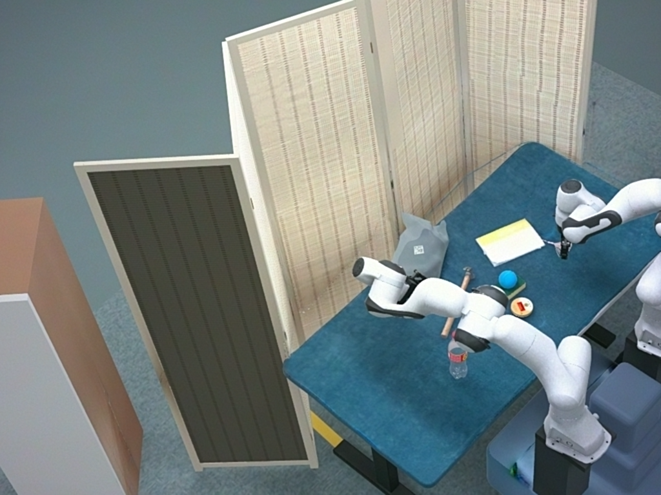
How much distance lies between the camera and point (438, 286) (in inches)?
154.86

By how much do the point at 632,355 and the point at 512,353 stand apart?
800mm

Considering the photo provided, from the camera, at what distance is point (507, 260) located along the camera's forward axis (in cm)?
468.1

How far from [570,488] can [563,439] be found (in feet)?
1.078

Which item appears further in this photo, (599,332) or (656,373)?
(599,332)

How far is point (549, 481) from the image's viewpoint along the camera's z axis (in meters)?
4.407

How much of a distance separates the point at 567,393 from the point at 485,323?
32.6 cm

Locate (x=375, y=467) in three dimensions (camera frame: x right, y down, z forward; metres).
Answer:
(0.173, 0.848, 4.892)

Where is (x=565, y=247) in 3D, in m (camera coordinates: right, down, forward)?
(0.802, 0.001, 4.349)

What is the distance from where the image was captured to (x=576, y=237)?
4146mm

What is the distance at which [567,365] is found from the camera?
12.815ft

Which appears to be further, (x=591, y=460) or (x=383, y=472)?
(x=383, y=472)

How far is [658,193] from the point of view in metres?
3.878

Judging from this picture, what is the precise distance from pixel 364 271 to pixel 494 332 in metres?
0.538

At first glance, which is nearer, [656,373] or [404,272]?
[404,272]

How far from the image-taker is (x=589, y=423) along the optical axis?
410.3 centimetres

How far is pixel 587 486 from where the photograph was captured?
4.533 metres
